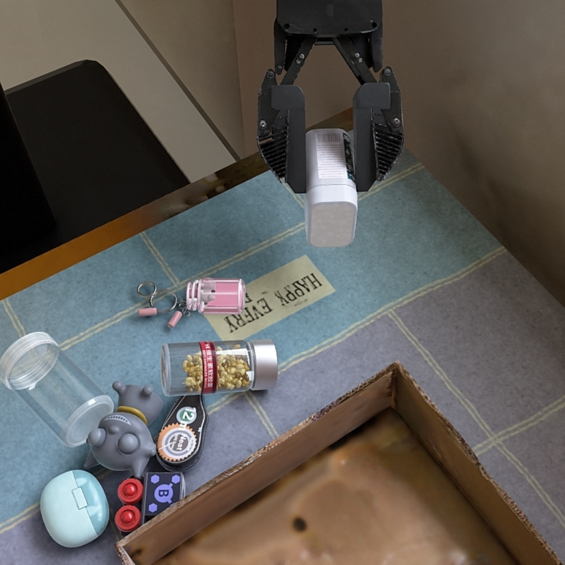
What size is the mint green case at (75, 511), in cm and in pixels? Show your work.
Physical span ≈ 5.8 cm
Opposite edges: (58, 476), (90, 541)
Apparent span = √((90 - 58)² + (541 - 476)²) = 72 px
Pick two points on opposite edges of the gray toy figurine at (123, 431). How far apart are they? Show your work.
Physical span ≈ 6.9 cm
Opposite edges: (116, 470), (133, 384)
Apparent span = √((133 - 116)² + (470 - 384)²) = 88 px
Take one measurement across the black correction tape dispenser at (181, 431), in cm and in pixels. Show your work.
Physical span ≈ 3.7 cm
Opposite edges: (160, 427), (205, 436)
Apparent span = √((205 - 160)² + (436 - 427)²) = 46 px
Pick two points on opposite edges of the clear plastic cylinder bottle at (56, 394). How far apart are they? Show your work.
Physical span ≈ 5.0 cm
Opposite edges: (36, 415), (81, 369)
Apparent span = √((81 - 36)² + (415 - 369)²) = 64 px
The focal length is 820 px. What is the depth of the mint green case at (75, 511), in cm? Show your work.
Depth = focal length × physical span / apparent span = 820 × 5.8 / 72 = 66.1 cm
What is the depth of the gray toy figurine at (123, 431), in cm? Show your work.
Depth = focal length × physical span / apparent span = 820 × 6.9 / 88 = 64.3 cm
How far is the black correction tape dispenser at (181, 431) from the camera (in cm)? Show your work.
Depth = focal length × physical span / apparent span = 820 × 3.7 / 46 = 66.0 cm
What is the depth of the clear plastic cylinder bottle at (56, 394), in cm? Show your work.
Depth = focal length × physical span / apparent span = 820 × 5.0 / 64 = 64.1 cm
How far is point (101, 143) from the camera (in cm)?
128.1
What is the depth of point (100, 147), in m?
1.276
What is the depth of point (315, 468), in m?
0.647
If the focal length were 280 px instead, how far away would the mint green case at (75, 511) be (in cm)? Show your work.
Depth = focal length × physical span / apparent span = 280 × 5.8 / 72 = 22.6 cm
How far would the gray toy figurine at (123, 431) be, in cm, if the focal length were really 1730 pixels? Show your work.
Depth = focal length × physical span / apparent span = 1730 × 6.9 / 88 = 135.6 cm
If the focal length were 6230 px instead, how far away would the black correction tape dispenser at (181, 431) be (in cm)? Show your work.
Depth = focal length × physical span / apparent span = 6230 × 3.7 / 46 = 501.1 cm
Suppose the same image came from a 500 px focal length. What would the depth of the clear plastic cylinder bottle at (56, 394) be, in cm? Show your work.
Depth = focal length × physical span / apparent span = 500 × 5.0 / 64 = 39.1 cm
